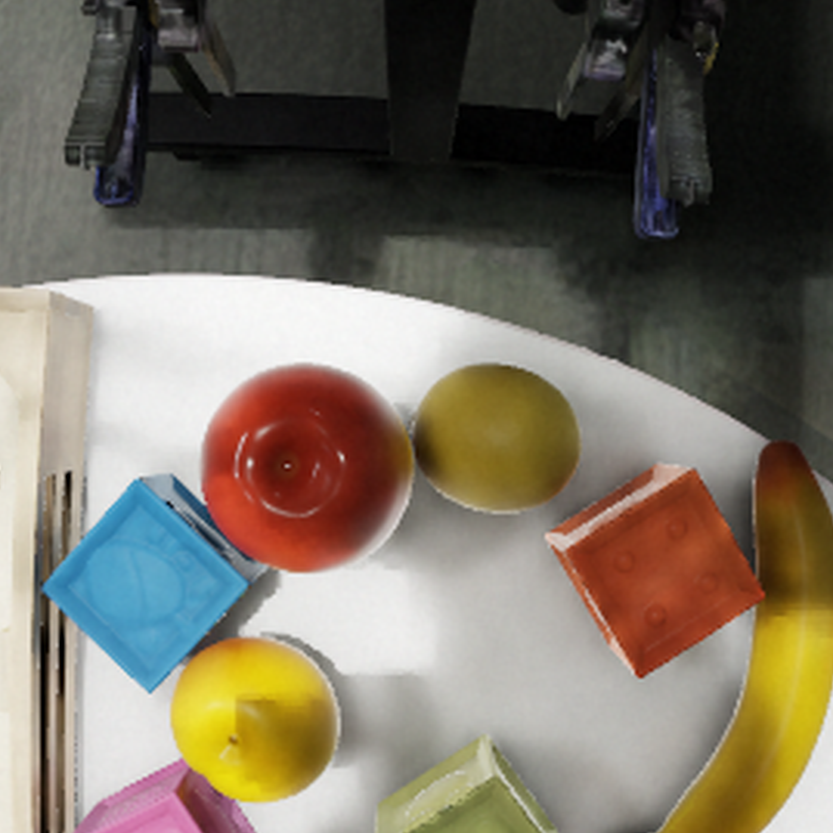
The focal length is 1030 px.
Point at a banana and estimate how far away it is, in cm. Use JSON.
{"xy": [785, 497], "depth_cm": 36.8}
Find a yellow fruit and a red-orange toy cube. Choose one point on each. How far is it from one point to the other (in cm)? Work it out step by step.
Yellow fruit: pixel (255, 682), depth ≈ 34.8 cm
Red-orange toy cube: pixel (658, 599), depth ≈ 34.8 cm
Offset across the image ≈ 14.2 cm
Depth offset = 34.8 − 34.8 = 0.0 cm
Distance = √(offset across the image² + depth offset²) = √(14.2² + 0.0²) = 14.2 cm
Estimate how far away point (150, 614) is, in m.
0.35
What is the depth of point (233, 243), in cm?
113.1
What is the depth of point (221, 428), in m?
0.34
